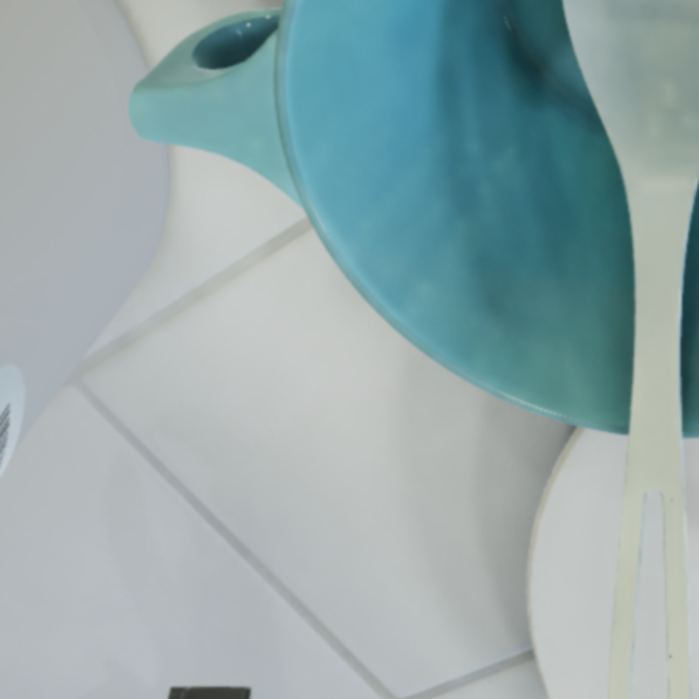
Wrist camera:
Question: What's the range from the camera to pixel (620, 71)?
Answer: 25.8 centimeters

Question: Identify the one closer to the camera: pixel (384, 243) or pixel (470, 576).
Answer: Pixel (384, 243)

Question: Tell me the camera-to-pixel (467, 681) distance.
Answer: 40.0 centimeters

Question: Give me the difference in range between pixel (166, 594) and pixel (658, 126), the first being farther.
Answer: 16.1 centimeters

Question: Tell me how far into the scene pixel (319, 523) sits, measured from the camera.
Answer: 38.4 centimeters

